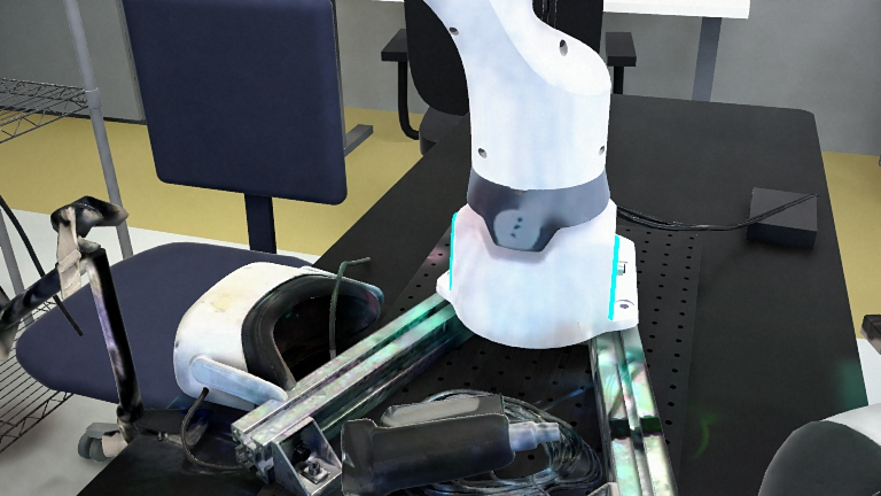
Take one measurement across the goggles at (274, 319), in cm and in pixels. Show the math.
Physical size ≈ 16.8 cm
Endpoints: (189, 394), (329, 273)
Size in the image = √((329 − 189)² + (394 − 273)²) = 185 px
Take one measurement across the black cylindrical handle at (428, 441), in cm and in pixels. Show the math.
Physical size ≈ 14.2 cm
Endpoints: (342, 461), (532, 419)
Size in the image = √((532 − 342)² + (461 − 419)²) = 195 px
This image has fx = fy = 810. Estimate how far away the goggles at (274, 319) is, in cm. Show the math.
Distance from the camera = focal length × physical size ÷ size in the image = 810 × 16.8 ÷ 185 = 73.6 cm
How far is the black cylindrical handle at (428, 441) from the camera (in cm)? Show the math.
Distance from the camera = focal length × physical size ÷ size in the image = 810 × 14.2 ÷ 195 = 59.0 cm
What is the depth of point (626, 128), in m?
1.349
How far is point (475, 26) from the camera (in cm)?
57.6
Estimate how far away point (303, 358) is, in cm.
77.3
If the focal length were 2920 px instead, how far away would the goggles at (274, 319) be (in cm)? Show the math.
Distance from the camera = focal length × physical size ÷ size in the image = 2920 × 16.8 ÷ 185 = 265.2 cm
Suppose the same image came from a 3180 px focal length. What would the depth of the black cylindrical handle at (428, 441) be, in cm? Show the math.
Distance from the camera = focal length × physical size ÷ size in the image = 3180 × 14.2 ÷ 195 = 231.6 cm
